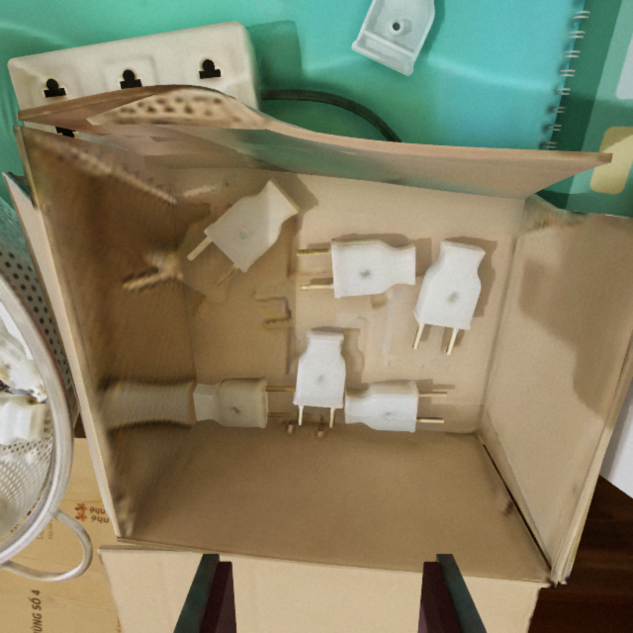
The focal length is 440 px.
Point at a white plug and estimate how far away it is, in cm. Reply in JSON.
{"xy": [322, 391], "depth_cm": 25.0}
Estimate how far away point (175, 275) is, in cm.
23.1
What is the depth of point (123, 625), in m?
0.213
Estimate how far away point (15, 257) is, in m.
0.175
